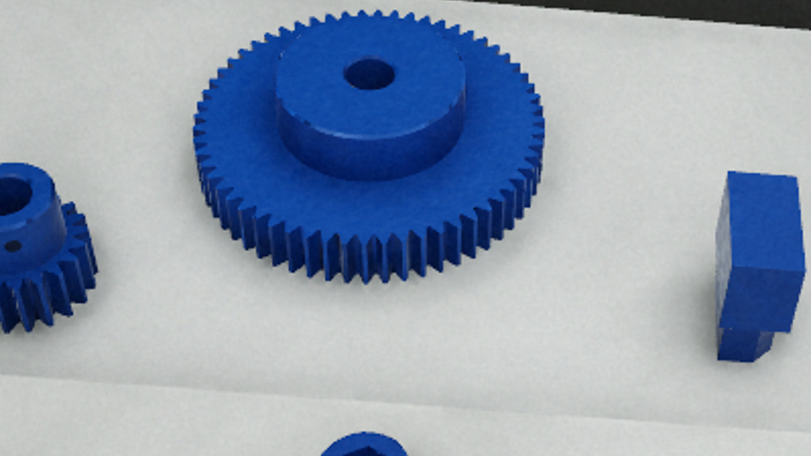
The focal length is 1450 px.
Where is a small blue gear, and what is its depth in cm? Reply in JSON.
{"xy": [9, 218], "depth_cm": 21.8}
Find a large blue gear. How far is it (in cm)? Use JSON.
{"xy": [281, 135], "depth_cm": 25.0}
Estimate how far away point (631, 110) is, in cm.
27.9
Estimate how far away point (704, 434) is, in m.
0.209
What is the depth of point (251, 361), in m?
0.228
